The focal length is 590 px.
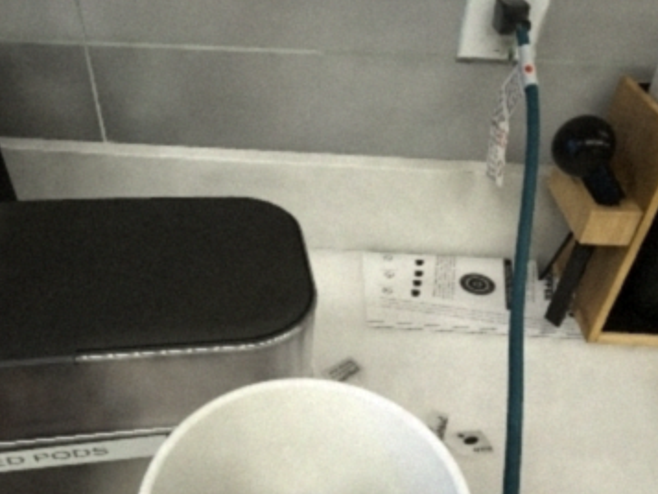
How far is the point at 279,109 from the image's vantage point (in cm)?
59.4

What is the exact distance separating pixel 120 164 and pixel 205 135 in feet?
0.30

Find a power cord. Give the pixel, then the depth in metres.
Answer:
(511, 478), 0.301 metres

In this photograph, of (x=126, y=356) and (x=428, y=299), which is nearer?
(x=126, y=356)

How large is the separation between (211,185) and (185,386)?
0.40m

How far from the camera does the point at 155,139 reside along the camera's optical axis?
615mm

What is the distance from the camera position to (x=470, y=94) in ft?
1.91

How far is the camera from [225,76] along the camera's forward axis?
1.895ft

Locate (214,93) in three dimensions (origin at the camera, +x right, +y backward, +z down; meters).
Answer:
(-0.112, -0.587, -0.147)

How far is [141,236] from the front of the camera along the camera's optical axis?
281mm

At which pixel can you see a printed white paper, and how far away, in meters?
[428,286], 0.606 meters

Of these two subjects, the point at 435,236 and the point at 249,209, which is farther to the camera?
the point at 435,236

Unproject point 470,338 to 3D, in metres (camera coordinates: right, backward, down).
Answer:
(0.130, -0.549, 0.086)

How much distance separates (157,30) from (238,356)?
42.1cm

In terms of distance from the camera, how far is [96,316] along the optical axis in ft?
0.76

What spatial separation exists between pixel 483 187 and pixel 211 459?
48.6cm

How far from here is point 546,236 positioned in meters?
0.64

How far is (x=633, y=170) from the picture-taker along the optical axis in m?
0.50

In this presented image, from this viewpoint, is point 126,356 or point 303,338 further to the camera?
point 303,338

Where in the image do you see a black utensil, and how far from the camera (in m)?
(577, 137), 0.497 m
